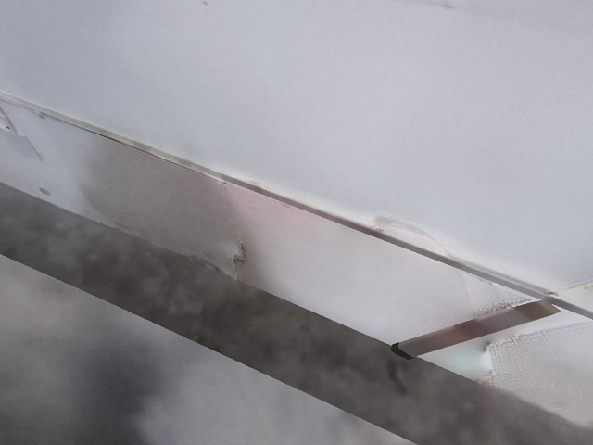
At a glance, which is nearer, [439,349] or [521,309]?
[521,309]

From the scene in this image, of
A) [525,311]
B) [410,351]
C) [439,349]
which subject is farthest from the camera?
[410,351]

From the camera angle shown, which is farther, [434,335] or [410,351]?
[410,351]

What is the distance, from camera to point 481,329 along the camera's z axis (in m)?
0.83

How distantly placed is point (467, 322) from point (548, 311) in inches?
6.00

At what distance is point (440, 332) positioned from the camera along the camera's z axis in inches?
35.73

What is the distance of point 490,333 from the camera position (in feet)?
2.73

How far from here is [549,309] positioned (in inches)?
28.02

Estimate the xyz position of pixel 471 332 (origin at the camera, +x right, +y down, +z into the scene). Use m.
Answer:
(0.312, 0.196, 0.856)

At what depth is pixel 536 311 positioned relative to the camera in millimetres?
731

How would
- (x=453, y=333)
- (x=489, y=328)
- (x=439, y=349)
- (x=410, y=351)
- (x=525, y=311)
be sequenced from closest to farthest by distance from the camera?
(x=525, y=311) → (x=489, y=328) → (x=453, y=333) → (x=439, y=349) → (x=410, y=351)

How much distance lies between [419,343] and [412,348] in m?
0.03

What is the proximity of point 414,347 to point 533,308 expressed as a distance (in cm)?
31.9

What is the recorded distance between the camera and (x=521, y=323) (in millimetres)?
769

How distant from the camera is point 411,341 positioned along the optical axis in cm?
99.0

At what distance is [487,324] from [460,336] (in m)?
0.08

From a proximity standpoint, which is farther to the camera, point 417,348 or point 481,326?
point 417,348

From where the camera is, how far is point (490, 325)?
32.02 inches

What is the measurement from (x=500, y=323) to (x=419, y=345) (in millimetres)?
223

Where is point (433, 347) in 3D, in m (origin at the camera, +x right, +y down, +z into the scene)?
(0.274, 0.250, 0.961)

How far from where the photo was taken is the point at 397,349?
103.6 centimetres

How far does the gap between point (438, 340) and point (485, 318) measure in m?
0.15

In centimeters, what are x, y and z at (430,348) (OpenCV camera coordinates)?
(27.1, 25.4, 96.9)
